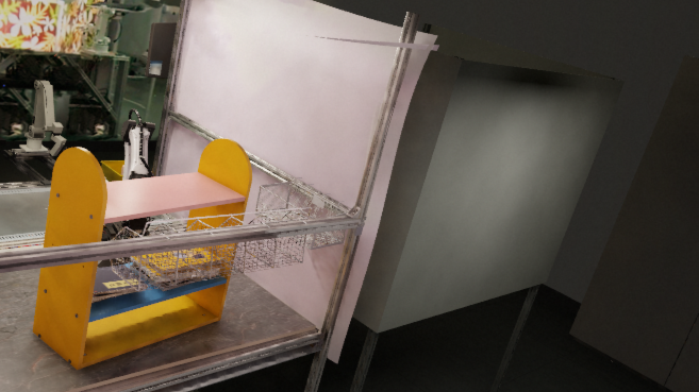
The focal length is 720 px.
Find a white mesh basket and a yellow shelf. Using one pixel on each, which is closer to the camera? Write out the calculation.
White mesh basket: at (319, 200), depth ≈ 226.7 cm
Yellow shelf: at (82, 180), depth ≈ 168.4 cm
Compare the depths: 168.4 < 226.7
Closer: yellow shelf
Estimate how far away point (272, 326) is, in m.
2.226
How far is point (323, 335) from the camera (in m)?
2.322
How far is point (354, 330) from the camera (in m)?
3.968
